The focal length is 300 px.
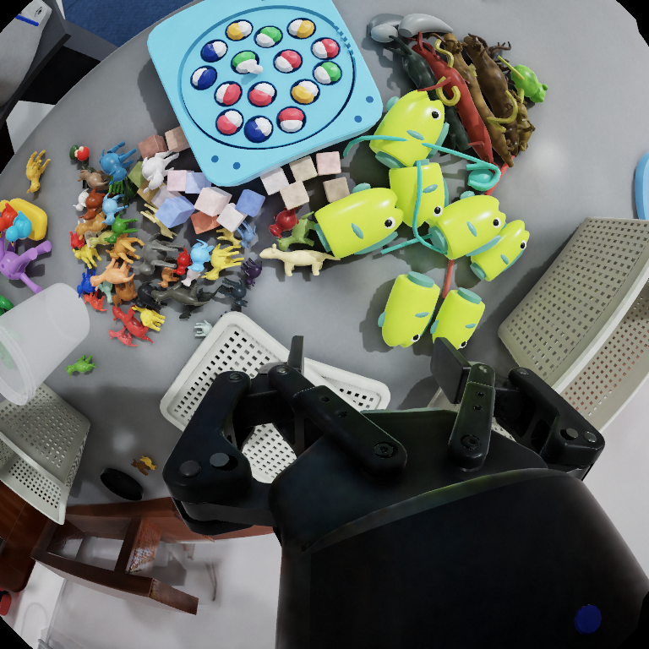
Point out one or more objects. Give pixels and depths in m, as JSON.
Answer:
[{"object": "yellow-green fish toy", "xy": [406, 301], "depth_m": 0.271}, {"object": "rubber creature", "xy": [500, 145], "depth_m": 0.222}, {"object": "small toy animal", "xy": [203, 253], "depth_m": 0.250}]

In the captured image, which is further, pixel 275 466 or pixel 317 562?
pixel 275 466

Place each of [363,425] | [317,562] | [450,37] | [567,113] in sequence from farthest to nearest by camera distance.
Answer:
[567,113] > [450,37] > [363,425] > [317,562]

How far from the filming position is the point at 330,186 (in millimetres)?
236

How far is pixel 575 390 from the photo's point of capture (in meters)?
0.30

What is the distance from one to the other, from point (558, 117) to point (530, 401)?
1.120ft

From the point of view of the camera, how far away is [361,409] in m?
0.33

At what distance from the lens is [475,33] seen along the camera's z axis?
0.576ft

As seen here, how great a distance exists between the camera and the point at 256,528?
0.47m

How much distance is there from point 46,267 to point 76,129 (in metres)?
0.17

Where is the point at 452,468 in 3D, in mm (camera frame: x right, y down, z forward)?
(35, 39, 70)

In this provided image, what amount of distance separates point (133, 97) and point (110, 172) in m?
0.09

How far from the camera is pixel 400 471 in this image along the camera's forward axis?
0.224 ft

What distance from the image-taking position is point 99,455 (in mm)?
418

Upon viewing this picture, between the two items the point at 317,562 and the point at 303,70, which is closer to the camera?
the point at 317,562

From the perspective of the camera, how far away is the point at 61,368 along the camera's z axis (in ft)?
1.08

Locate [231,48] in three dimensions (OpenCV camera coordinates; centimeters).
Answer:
(-7.7, -22.6, 16.4)

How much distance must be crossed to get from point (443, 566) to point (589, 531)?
23mm
